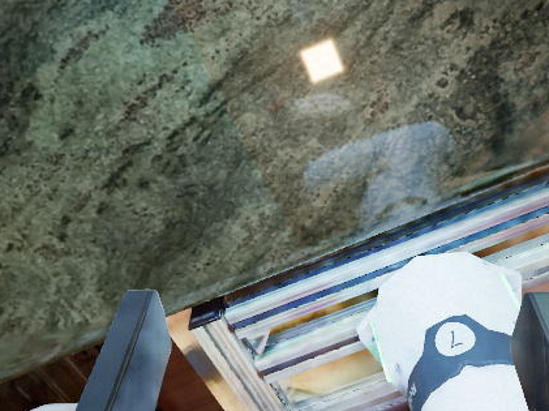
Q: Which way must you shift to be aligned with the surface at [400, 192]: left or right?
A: Right.
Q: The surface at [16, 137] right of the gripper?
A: No.
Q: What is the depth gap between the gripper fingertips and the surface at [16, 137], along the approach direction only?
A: 0.274 m.
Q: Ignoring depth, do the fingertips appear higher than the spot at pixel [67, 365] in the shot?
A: Yes.
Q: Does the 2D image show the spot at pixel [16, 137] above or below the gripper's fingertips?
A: Above.
